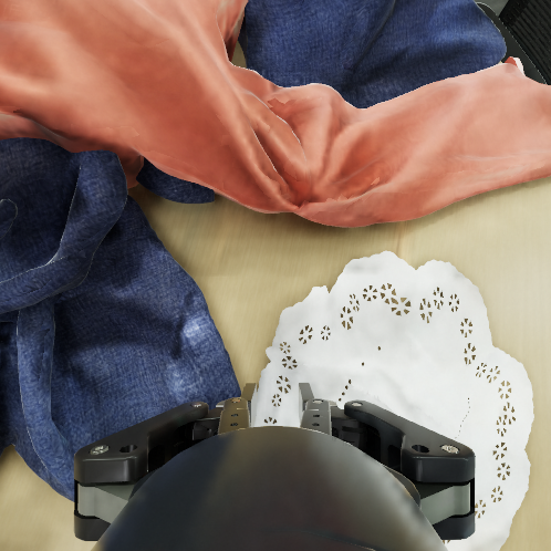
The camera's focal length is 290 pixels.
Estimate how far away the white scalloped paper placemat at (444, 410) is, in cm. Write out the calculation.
True size ≈ 22.5 cm
Endpoints: (295, 304), (529, 471)
Apparent size = √((529 − 295)² + (471 − 304)²) = 287 px
Distance = focal length × true size / apparent size = 290 × 22.5 / 287 = 22.7 cm
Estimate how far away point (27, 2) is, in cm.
16.0
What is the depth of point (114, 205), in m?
0.175
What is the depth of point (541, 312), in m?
0.258
